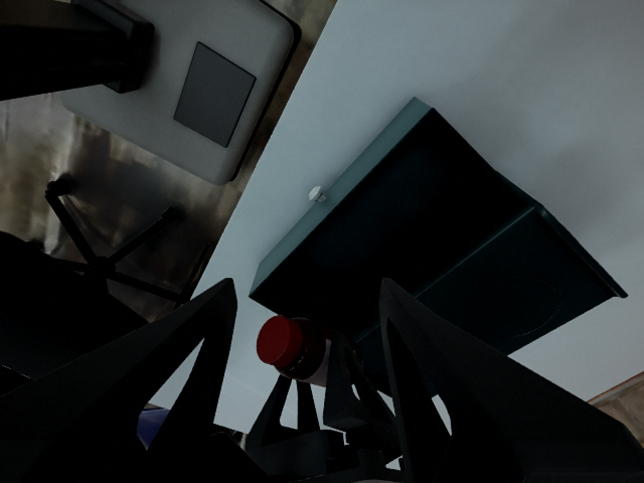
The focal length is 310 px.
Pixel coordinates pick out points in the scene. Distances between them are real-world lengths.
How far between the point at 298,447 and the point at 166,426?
4.90 inches

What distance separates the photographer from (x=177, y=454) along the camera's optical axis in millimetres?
85

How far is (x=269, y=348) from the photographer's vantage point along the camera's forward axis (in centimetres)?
21.9

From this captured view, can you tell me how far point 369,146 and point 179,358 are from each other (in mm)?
246

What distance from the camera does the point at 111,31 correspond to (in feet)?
1.977

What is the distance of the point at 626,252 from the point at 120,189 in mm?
1355

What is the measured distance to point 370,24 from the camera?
239 millimetres

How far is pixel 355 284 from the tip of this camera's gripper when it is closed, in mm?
258

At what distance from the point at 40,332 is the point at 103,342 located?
6.69 inches

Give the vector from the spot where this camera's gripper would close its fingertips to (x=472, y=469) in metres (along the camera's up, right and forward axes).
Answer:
(-0.019, 0.030, -0.067)

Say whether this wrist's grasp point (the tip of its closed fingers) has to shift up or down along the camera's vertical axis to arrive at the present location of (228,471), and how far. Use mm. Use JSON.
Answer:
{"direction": "down", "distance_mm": 77}

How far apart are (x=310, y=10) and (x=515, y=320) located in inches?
36.11

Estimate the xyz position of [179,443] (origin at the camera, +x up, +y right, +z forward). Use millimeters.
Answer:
(-56, -40, 87)

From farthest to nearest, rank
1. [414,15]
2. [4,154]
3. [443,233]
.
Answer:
[4,154], [443,233], [414,15]

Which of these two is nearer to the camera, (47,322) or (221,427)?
(47,322)

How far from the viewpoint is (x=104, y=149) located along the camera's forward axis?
106.3cm

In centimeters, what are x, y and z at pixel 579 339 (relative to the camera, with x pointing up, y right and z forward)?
(-13.2, 34.6, 41.9)

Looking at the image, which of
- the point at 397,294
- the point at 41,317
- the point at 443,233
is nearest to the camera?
the point at 397,294

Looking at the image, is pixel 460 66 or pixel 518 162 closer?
pixel 460 66

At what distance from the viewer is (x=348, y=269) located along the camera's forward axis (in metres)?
0.359

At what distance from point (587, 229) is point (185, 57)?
84.5cm

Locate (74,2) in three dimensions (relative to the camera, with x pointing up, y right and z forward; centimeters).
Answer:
(47.5, -49.1, 61.9)

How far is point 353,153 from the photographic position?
0.292m

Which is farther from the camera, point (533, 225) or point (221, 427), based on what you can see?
point (221, 427)

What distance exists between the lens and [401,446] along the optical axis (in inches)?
3.64

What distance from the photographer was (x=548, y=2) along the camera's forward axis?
229 millimetres

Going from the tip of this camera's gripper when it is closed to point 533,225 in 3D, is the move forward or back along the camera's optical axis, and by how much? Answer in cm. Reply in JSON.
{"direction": "forward", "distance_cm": 12.6}
